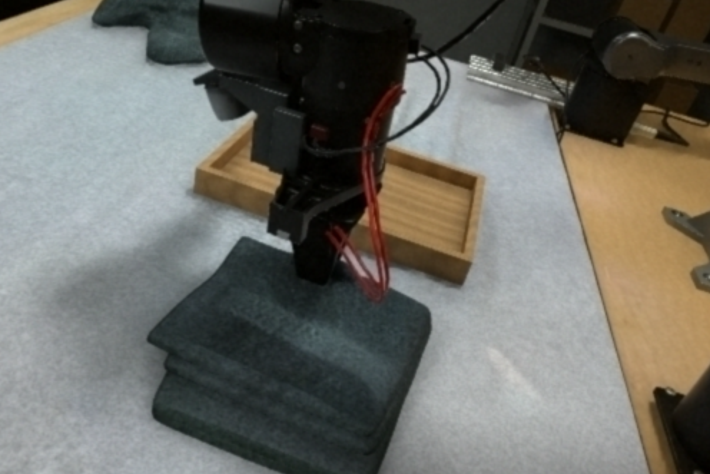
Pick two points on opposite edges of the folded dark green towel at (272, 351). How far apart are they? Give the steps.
Physical size ~ 15.5 cm
Edges: (169, 313), (405, 402)
Size in the image = sqrt((405 - 169)**2 + (402 - 313)**2) = 252 px
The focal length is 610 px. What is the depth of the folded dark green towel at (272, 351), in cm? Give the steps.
Distance from the camera = focal length * physical size / size in the image = 610 * 15.5 / 252 = 37.5 cm
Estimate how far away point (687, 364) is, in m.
0.488
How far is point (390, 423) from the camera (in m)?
0.356
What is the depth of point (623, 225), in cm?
66.5
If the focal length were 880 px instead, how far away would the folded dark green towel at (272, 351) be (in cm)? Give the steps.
Distance from the camera = focal length * physical size / size in the image = 880 * 15.5 / 252 = 54.1 cm
